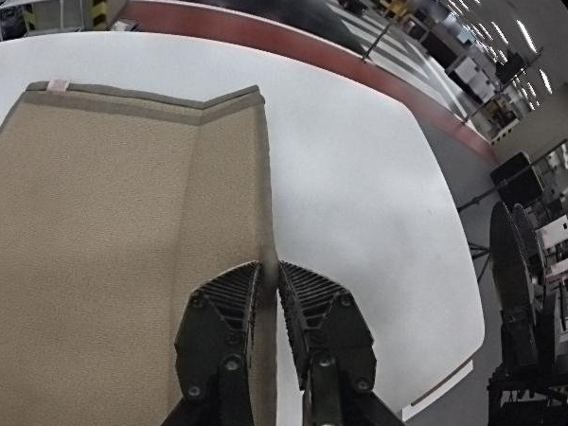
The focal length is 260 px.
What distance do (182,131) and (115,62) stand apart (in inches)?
6.95

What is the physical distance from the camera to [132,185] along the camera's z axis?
0.679 feet

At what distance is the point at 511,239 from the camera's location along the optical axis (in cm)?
13.1

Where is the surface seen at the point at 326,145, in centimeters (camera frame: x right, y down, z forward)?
(6.2, -9.7, 36.1)

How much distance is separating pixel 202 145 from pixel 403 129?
0.459 meters

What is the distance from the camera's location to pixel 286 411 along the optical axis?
0.191 m

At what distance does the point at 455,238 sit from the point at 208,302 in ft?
1.666

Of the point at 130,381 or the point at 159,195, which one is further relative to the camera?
the point at 159,195

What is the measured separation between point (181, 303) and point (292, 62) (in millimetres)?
455

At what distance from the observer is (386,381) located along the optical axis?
24.7 centimetres

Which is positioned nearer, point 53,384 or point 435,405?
point 53,384

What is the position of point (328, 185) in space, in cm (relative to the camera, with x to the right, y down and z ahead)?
(5.8, -3.6, 32.8)

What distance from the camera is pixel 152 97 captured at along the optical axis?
262 millimetres

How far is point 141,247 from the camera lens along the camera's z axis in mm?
187

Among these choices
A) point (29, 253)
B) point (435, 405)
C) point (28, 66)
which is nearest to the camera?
point (29, 253)

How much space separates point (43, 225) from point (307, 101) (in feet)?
1.289

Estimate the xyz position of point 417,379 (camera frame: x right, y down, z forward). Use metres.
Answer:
(0.186, 0.220, 0.267)

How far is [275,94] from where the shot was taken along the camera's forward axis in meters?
0.366

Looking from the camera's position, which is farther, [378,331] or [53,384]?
[378,331]

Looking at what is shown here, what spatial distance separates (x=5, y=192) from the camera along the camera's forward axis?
13.9 cm

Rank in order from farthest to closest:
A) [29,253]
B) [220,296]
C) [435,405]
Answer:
[435,405]
[29,253]
[220,296]

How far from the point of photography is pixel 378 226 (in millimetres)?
339

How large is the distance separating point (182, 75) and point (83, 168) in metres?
0.196
